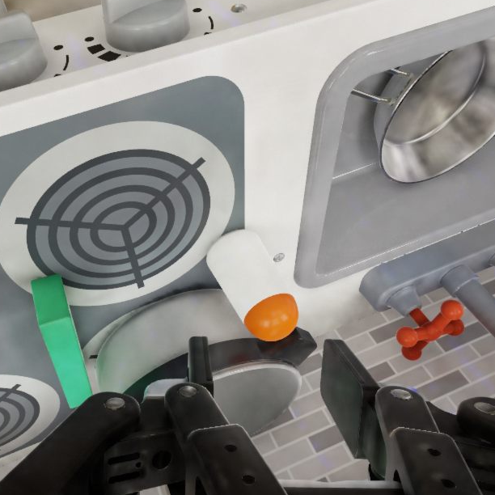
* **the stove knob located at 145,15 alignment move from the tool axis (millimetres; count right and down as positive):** (-45, -132)
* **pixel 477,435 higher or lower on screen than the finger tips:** lower
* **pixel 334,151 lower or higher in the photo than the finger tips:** higher
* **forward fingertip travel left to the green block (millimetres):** 55
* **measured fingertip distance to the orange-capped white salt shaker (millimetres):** 72
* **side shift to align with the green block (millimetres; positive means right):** -88
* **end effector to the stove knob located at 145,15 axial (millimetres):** 65
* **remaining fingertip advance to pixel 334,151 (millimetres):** 86
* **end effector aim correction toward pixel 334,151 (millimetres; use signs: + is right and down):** (+49, -73)
